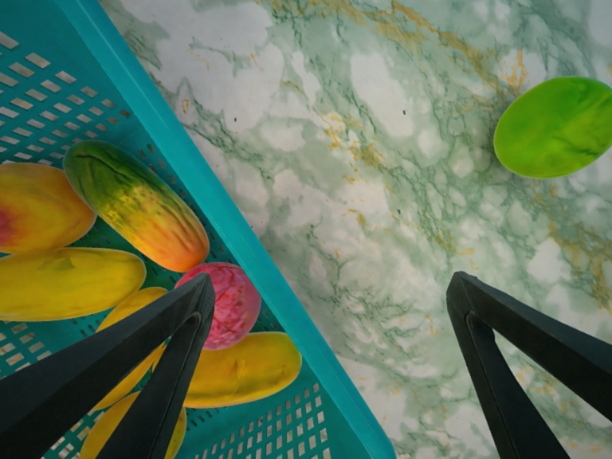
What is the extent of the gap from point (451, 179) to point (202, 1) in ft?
0.880

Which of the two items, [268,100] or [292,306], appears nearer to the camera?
[292,306]

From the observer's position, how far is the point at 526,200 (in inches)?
8.67

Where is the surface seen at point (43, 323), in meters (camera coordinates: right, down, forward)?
(-0.233, 0.085, 0.240)

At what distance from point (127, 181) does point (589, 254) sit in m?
0.434

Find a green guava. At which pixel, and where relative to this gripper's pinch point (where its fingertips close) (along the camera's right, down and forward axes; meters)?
[550, 148], offset (0.168, -0.081, 0.065)

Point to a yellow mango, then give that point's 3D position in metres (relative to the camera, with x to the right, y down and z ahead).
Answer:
(36, 276), at (-0.186, 0.033, 0.186)

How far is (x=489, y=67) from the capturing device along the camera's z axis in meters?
0.205

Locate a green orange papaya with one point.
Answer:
[103, 179]

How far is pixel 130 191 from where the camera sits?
0.179 m

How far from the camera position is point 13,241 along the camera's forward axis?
176 millimetres

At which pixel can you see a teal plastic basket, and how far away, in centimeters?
(78, 41), 14.3 centimeters

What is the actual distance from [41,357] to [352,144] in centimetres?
36.1

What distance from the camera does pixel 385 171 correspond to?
22.1 centimetres

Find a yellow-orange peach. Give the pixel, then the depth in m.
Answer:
[2, 222], 0.169 m

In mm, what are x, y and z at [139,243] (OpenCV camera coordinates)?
(-114, 10, 180)

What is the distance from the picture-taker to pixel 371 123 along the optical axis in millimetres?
215

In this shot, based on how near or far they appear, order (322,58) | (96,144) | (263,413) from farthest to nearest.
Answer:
(263,413)
(322,58)
(96,144)

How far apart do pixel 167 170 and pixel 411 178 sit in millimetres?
224

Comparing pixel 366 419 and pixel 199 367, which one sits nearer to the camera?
pixel 366 419

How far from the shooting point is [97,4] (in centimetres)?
11.6

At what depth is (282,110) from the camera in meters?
0.217
